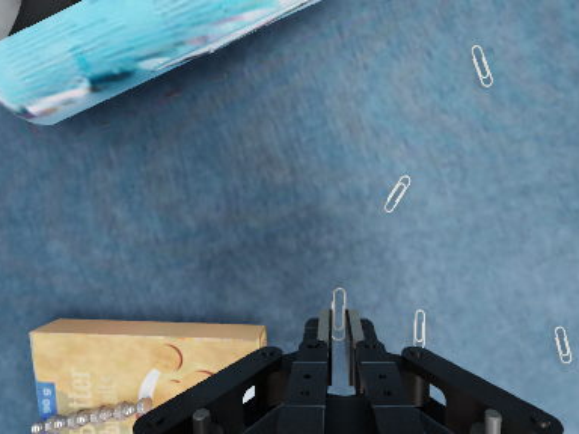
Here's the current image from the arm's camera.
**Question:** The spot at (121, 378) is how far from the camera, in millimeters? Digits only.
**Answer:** 266

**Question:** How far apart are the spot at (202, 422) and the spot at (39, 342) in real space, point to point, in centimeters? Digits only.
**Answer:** 21

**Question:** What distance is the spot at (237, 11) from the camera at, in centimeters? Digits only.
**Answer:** 22

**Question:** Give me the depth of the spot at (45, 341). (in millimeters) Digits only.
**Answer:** 270

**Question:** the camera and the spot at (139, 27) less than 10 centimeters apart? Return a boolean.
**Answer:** false

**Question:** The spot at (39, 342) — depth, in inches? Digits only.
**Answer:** 11

